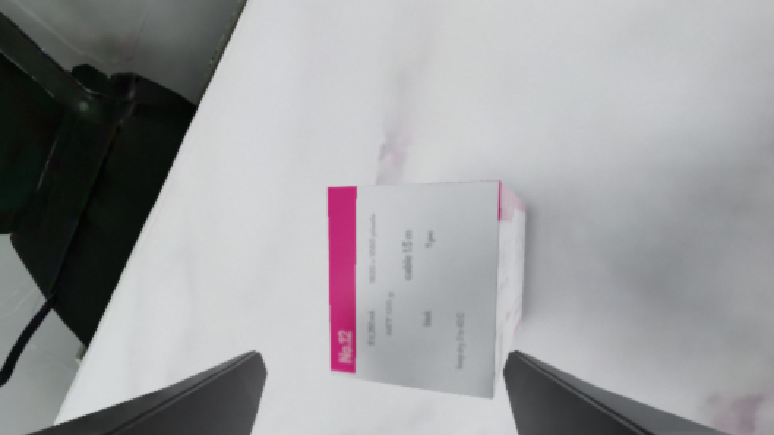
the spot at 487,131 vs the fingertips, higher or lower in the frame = higher
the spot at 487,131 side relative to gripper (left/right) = right
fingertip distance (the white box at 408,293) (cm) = 3.3
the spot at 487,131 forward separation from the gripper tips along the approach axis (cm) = 17.2
